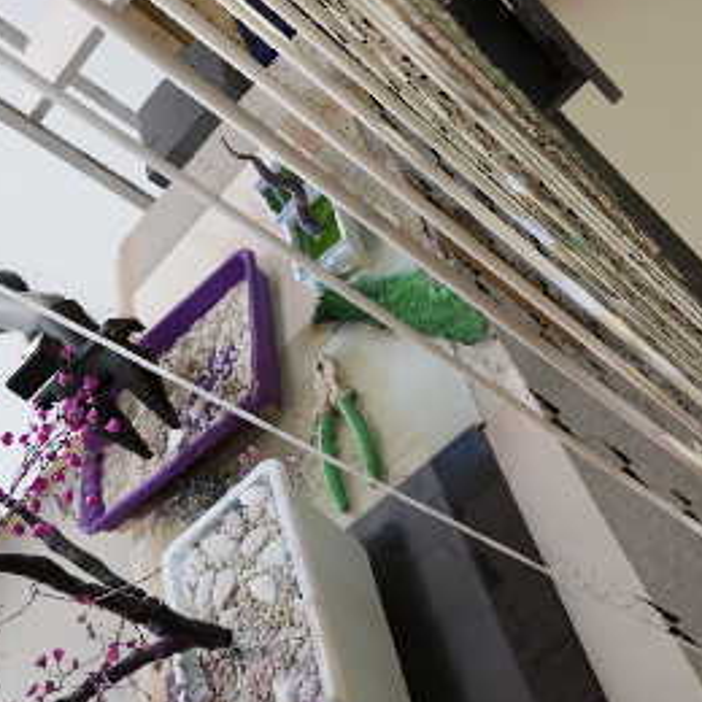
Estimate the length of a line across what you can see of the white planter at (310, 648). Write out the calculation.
Physical size ≈ 16.5 cm
Edges: (175, 676), (391, 632)
Apparent size = √((391 - 175)² + (676 - 632)²) = 220 px
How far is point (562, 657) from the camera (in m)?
0.611
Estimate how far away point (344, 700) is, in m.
0.574
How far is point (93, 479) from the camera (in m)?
1.135
